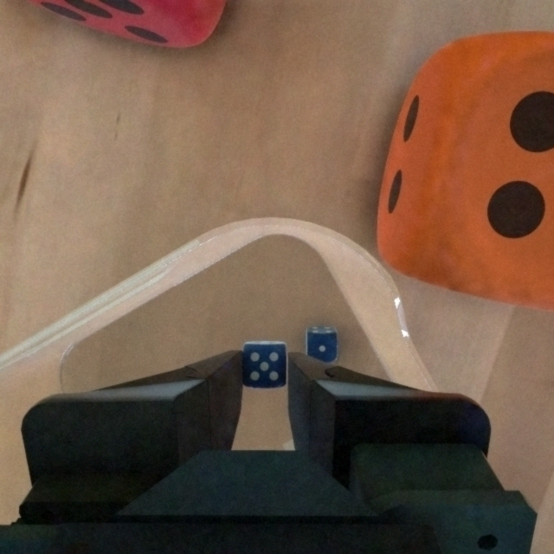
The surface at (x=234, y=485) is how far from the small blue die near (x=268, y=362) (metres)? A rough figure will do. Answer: 0.09
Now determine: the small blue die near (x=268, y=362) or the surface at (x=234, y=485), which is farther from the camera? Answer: small blue die near (x=268, y=362)
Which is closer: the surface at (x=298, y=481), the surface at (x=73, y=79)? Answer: surface at (x=298, y=481)
